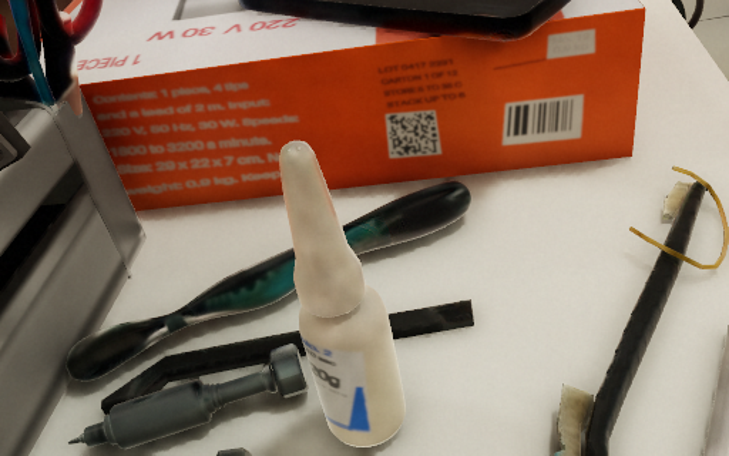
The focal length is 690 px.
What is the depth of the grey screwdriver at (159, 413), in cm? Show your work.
Actual span ≈ 8.5 cm
Edge pixels: (68, 444), (303, 366)
Apparent span = √((303 − 68)² + (444 − 366)²) = 248 px
Distance = focal length × actual span / apparent span = 690 × 8.5 / 248 = 23.6 cm
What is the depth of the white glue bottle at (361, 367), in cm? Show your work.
Actual span ≈ 2.7 cm
Edge pixels: (314, 382), (397, 357)
Apparent span = √((397 − 314)² + (382 − 357)²) = 87 px
Distance = focal length × actual span / apparent span = 690 × 2.7 / 87 = 21.4 cm
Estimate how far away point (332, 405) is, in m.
0.214
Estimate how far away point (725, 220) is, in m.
0.282
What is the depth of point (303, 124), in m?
0.326
